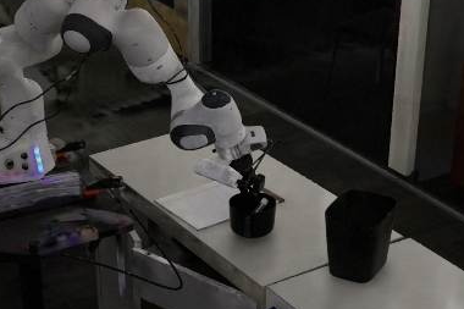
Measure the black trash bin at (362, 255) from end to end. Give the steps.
Actual size ≈ 24.3 cm
Opposite edges: (347, 280), (364, 190)
Apparent size = √((364 − 347)² + (280 − 190)²) = 92 px
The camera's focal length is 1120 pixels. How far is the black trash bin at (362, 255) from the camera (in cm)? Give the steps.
Distance = focal length × actual size ÷ apparent size = 1120 × 24.3 ÷ 92 = 295.8 cm
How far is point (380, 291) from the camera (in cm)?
274.7
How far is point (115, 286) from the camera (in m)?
3.463
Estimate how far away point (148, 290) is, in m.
3.099
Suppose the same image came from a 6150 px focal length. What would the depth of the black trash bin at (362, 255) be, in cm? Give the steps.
Distance = focal length × actual size ÷ apparent size = 6150 × 24.3 ÷ 92 = 1624.4 cm
